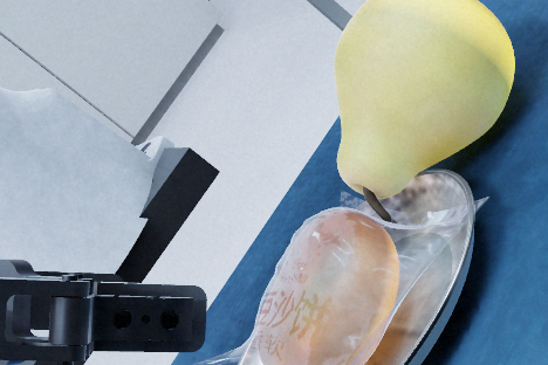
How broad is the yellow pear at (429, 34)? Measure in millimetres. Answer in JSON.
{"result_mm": 82}
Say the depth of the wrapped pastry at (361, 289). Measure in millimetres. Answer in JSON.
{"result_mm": 532}
